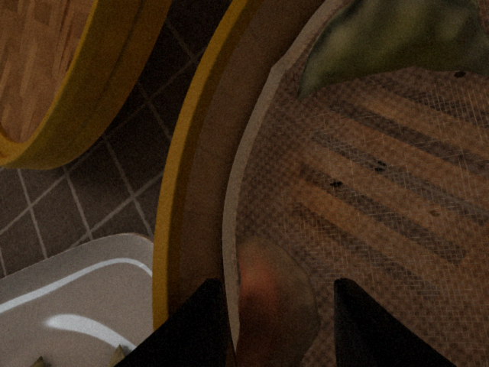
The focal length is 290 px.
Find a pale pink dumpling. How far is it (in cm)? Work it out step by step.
Position in the image: (276, 317)
Edges: (238, 300), (317, 300)
Size in pixels = 317 - 238 = 79 px
True size ≈ 2.4 cm
Depth = focal length * true size / size in pixels = 290 * 2.4 / 79 = 8.8 cm
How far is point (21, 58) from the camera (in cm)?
19.6
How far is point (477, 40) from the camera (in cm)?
8.3
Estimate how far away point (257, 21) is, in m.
0.096
